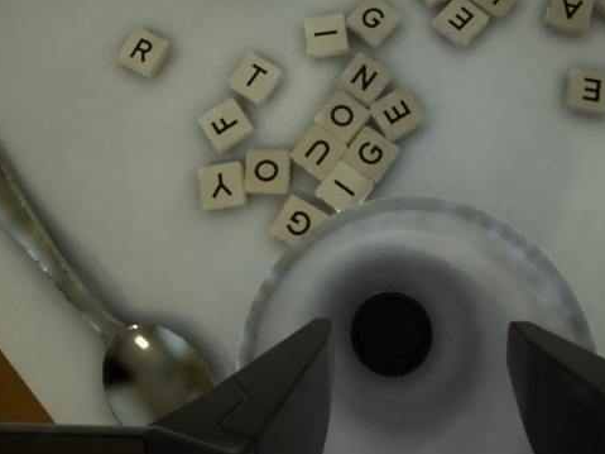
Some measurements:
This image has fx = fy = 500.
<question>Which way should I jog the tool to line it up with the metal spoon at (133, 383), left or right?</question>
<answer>left</answer>
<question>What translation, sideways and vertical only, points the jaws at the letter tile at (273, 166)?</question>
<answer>55 millimetres left, then 20 millimetres up</answer>
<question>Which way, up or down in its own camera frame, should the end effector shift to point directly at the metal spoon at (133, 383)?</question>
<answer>down</answer>
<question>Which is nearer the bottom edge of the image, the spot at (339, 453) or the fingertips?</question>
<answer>the spot at (339, 453)</answer>
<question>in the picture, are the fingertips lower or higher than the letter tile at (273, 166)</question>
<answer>lower</answer>
